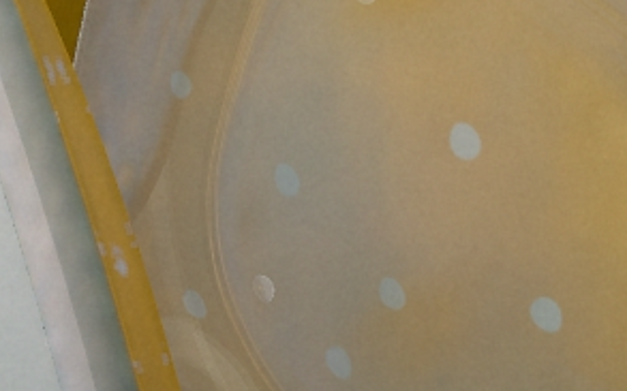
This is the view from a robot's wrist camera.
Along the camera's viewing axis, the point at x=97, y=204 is 79 mm out.
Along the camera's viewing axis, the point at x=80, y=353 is 71 mm out.
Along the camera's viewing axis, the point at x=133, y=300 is 80 mm out.
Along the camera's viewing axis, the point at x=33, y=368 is 129 mm out.
